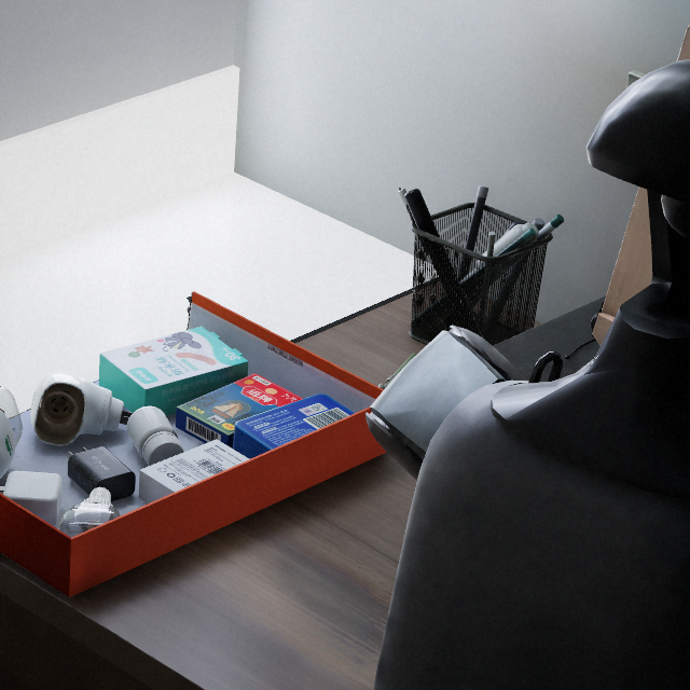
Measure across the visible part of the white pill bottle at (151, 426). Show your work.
True size ≈ 3.1 cm
Opposite edges: (132, 440), (166, 417)
Apparent size = √((166 − 132)² + (440 − 417)²) = 41 px
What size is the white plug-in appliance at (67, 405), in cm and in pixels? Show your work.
True size ≈ 6.4 cm
Opposite edges: (31, 416), (112, 393)
Apparent size = √((112 − 31)² + (416 − 393)²) = 84 px
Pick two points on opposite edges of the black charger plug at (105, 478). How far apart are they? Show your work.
True size ≈ 4.8 cm
Opposite edges: (76, 453), (126, 496)
Apparent size = √((126 − 76)² + (496 − 453)²) = 66 px
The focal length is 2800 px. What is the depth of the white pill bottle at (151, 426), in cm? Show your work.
Distance from the camera = focal length × true size / apparent size = 2800 × 3.1 / 41 = 211.7 cm
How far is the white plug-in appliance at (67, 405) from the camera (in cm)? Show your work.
Distance from the camera = focal length × true size / apparent size = 2800 × 6.4 / 84 = 213.3 cm
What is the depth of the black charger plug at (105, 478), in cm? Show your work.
Distance from the camera = focal length × true size / apparent size = 2800 × 4.8 / 66 = 203.6 cm
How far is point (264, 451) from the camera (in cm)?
202.7
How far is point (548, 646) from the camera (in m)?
1.380
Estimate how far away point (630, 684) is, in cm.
135.2
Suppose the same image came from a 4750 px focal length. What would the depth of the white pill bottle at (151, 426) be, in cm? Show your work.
Distance from the camera = focal length × true size / apparent size = 4750 × 3.1 / 41 = 359.1 cm
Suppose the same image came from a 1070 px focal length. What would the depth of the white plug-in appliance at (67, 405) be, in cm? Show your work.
Distance from the camera = focal length × true size / apparent size = 1070 × 6.4 / 84 = 81.5 cm
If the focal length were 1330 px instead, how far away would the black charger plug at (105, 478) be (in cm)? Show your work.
Distance from the camera = focal length × true size / apparent size = 1330 × 4.8 / 66 = 96.7 cm
